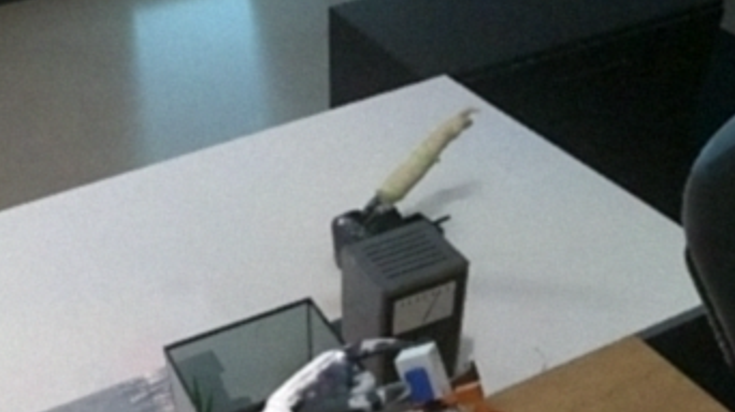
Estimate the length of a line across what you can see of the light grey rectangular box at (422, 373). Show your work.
Real size ≈ 5.1 cm
Opposite edges: (414, 347), (431, 399)
Size in the image = √((431 − 414)² + (399 − 347)²) = 55 px
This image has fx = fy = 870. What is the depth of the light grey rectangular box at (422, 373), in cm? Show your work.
Depth = focal length × real size ÷ size in the image = 870 × 5.1 ÷ 55 = 80.7 cm
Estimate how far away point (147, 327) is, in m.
1.298
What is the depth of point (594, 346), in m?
1.195
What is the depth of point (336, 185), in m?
1.538
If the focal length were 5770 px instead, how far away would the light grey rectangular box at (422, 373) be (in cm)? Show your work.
Depth = focal length × real size ÷ size in the image = 5770 × 5.1 ÷ 55 = 535.0 cm
